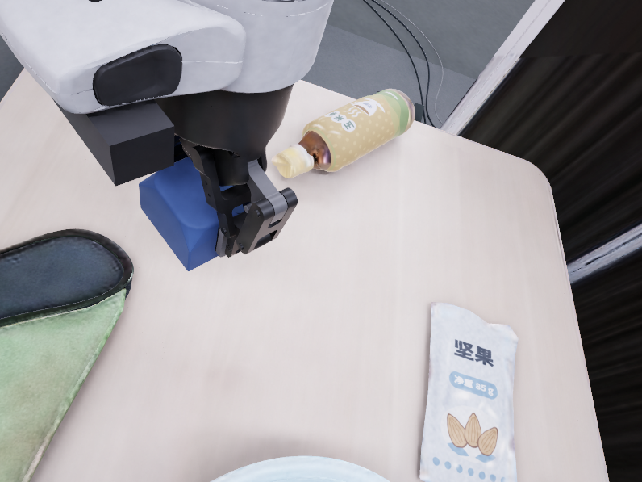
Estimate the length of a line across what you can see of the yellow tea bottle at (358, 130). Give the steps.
True size ≈ 6.5 cm
Opposite edges: (345, 105), (370, 151)
Apparent size = √((370 - 345)² + (151 - 105)²) = 52 px
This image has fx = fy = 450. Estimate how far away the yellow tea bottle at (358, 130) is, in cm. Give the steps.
Depth = focal length · true size / apparent size = 450 · 6.5 / 52 = 56.2 cm
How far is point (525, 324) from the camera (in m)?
0.569
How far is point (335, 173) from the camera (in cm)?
56.6
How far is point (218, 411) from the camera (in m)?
0.390
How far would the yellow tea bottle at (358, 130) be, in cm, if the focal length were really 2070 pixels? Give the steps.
Depth = focal length · true size / apparent size = 2070 · 6.5 / 52 = 258.8 cm
